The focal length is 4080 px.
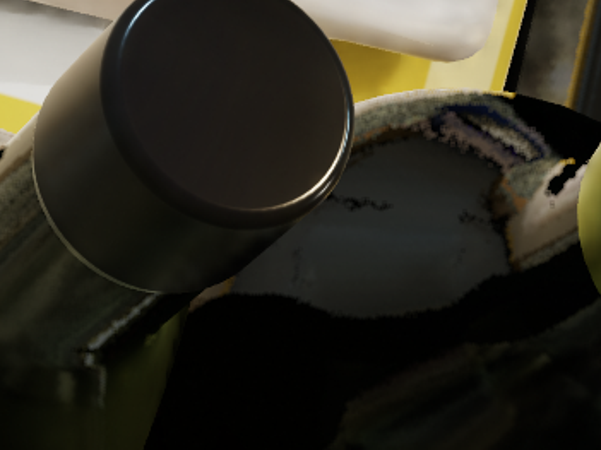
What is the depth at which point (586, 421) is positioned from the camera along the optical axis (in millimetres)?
524

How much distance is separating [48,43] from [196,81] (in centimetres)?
24.7

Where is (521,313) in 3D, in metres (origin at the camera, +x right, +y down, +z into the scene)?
(0.028, 0.011, 0.520)

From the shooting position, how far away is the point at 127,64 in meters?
0.445

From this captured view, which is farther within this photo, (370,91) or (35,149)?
(370,91)

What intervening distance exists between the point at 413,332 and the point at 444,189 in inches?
0.83

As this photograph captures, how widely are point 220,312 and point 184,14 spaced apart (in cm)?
10.4

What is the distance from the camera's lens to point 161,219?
44.7 centimetres

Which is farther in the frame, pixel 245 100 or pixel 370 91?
pixel 370 91

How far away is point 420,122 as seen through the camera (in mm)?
552

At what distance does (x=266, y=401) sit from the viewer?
0.539 m

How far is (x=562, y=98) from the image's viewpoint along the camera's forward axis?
0.733m

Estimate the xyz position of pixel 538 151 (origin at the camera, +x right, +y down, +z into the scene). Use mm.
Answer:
(32, -10, 543)

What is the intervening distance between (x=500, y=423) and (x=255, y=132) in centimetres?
9.1

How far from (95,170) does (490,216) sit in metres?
0.094

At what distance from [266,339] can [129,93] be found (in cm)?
10.1

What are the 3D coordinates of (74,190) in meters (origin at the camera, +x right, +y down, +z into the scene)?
(-0.025, -0.004, 0.455)

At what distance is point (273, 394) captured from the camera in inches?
21.18

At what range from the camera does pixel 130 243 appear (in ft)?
1.489

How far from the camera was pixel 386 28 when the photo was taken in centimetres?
69.4
